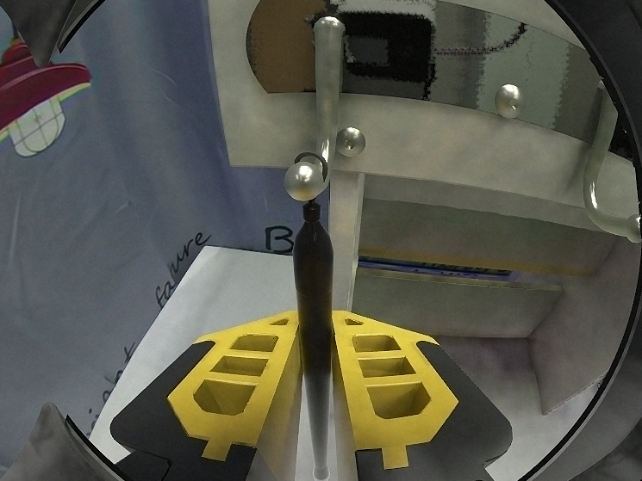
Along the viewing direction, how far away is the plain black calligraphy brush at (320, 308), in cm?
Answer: Approximately 6.8cm.
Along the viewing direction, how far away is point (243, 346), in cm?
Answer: Approximately 7.1cm.
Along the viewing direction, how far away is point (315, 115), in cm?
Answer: Approximately 6.8cm.
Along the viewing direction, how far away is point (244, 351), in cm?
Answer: Approximately 6.0cm.
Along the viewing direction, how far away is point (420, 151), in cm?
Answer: Approximately 6.9cm.
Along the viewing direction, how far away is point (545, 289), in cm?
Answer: Approximately 28.3cm.
